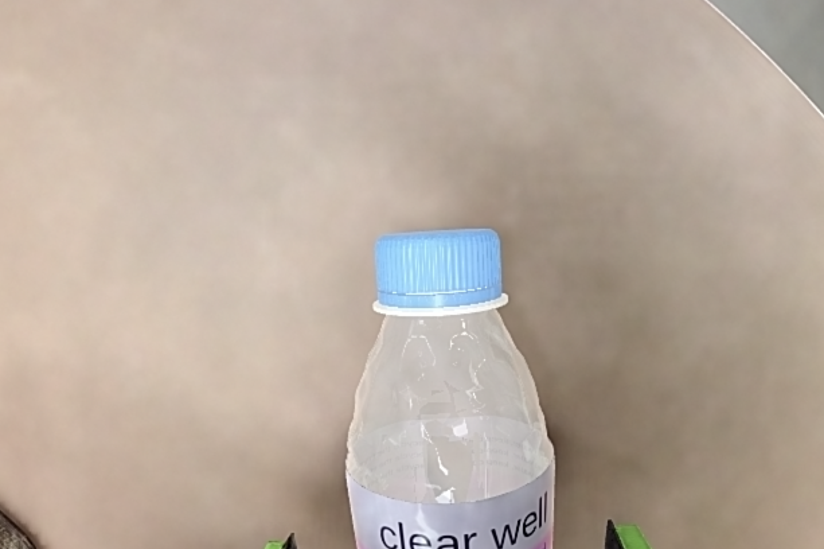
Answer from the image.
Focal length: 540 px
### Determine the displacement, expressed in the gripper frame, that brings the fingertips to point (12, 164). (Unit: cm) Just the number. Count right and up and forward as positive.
-15.6, 11.8, 2.5

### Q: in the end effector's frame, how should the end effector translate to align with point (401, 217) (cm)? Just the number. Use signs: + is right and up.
-1.3, 9.1

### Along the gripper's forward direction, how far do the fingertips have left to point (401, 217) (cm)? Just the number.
2.5

